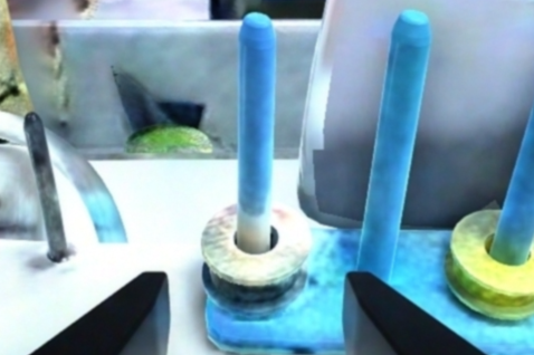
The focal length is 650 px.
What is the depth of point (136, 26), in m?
0.760
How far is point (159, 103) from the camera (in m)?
0.791
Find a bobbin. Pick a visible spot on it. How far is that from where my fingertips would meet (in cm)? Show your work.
Where the fingertips would meet: at (256, 299), depth: about 11.2 cm
Bobbin: at (270, 285), depth: about 12.8 cm
Ahead = object depth - fingertip depth = 12.8 - 11.2 = 1.6 cm
Right of the fingertips: about 0.3 cm
Down from the fingertips: about -0.1 cm
Distance = sqrt(ahead^2 + right^2 + down^2) = sqrt(1.6^2 + 0.3^2 + (-0.1)^2) = 1.6 cm
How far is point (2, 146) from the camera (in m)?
0.189
